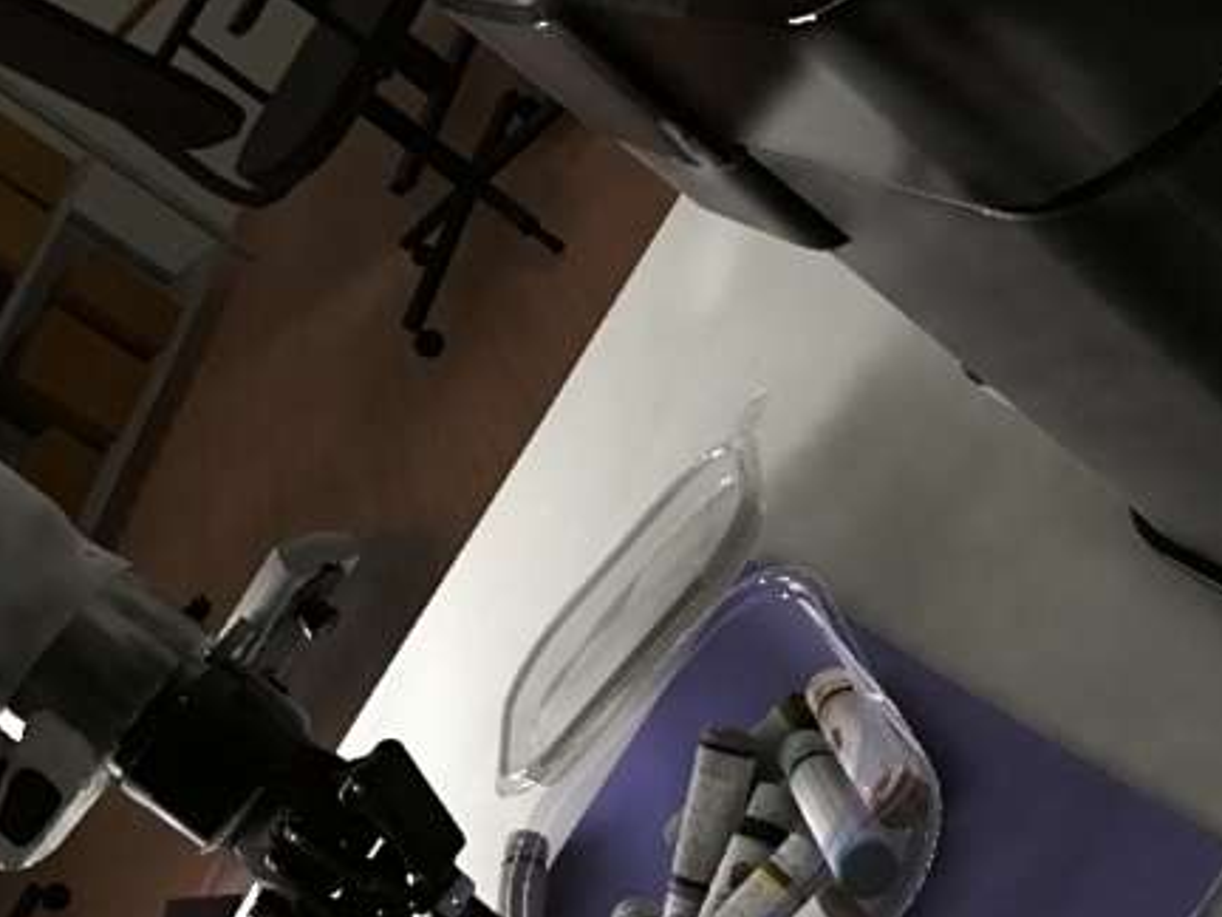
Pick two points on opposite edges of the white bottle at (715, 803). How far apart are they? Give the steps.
Physical span: about 6.7 cm
Edge pixels: (694, 899), (732, 727)
Apparent span = sqrt((732 - 694)^2 + (899 - 727)^2) = 176 px
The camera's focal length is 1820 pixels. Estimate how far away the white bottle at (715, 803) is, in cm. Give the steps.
Depth = focal length * physical span / apparent span = 1820 * 6.7 / 176 = 69.3 cm
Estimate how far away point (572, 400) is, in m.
1.08
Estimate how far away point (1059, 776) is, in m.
0.60
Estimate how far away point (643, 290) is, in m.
1.08
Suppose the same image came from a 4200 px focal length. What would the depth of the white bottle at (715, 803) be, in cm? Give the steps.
Depth = focal length * physical span / apparent span = 4200 * 6.7 / 176 = 159.9 cm
